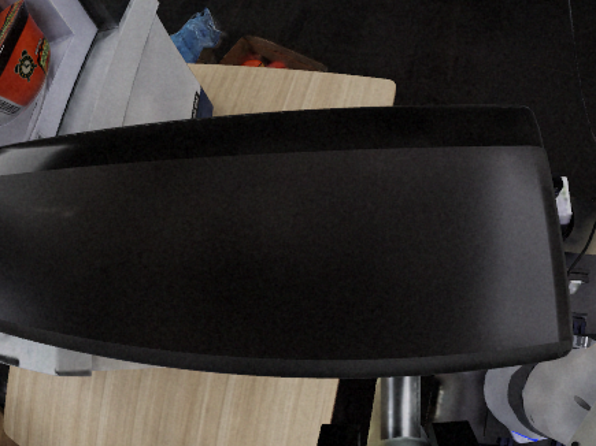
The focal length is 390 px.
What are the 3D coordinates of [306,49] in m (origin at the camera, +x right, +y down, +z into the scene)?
(0.018, -0.827, 1.770)

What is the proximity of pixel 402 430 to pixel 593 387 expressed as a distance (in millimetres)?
332

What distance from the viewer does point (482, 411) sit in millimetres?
519

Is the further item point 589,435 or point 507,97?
point 507,97

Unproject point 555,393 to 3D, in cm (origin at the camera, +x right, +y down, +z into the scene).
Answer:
(23.5, 17.2, 29.5)

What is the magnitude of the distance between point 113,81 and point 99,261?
1.537 feet

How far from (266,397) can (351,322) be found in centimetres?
59.8

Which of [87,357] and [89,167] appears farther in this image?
[87,357]

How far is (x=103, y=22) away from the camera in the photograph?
1.400 ft

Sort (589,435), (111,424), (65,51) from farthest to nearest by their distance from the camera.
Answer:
(111,424), (65,51), (589,435)

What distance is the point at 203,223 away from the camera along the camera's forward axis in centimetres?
4.3

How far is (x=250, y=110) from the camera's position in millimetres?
740

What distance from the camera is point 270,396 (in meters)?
0.572

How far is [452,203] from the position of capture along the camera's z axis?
38mm

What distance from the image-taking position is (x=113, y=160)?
0.049 metres

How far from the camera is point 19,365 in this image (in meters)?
0.324

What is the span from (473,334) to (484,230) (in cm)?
1.1
